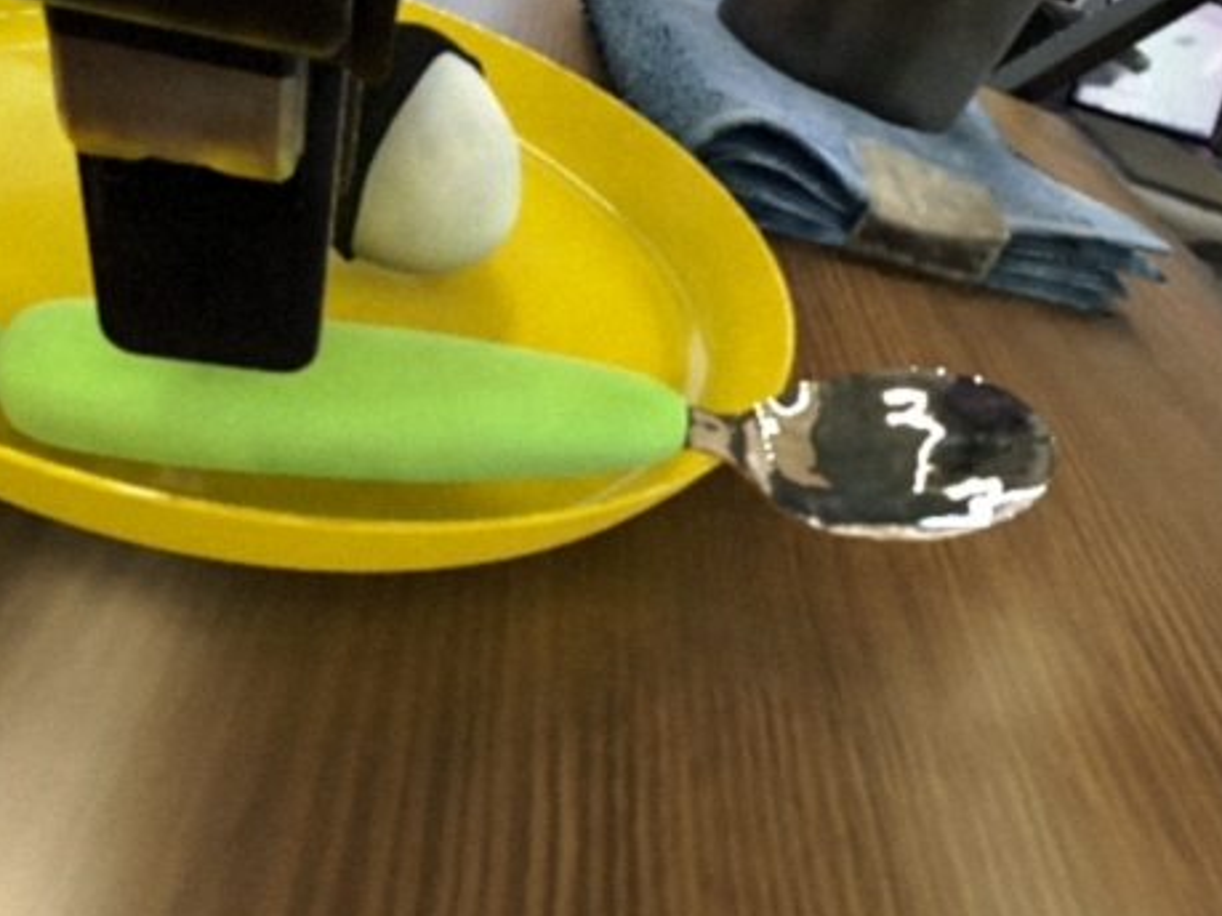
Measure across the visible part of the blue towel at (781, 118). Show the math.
Physical size ≈ 19.3 cm
Edge pixels: (580, 13), (1122, 298)
Apparent size = sqrt((1122 - 580)^2 + (298 - 13)^2) = 612 px
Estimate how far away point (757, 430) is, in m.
0.14
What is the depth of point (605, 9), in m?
0.30
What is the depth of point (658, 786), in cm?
11.4
